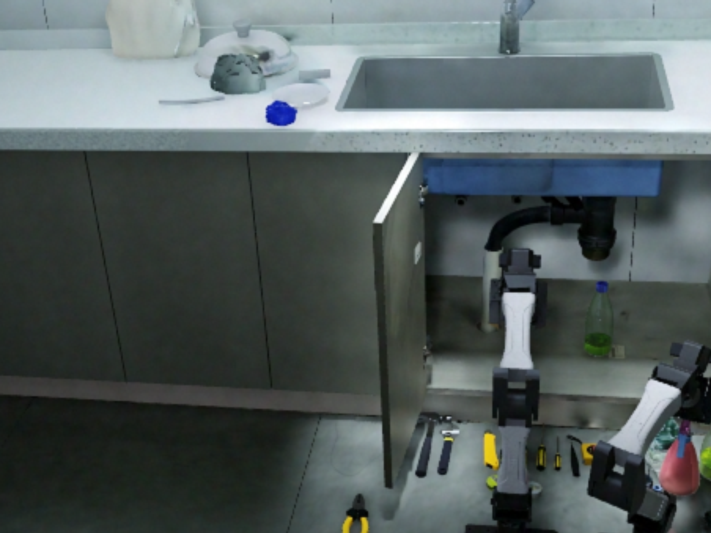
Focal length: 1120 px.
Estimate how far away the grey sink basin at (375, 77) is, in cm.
259.1
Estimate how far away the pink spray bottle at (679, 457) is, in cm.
259.6
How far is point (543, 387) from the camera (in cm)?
272.7
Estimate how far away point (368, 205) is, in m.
2.526
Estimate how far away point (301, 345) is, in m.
2.755
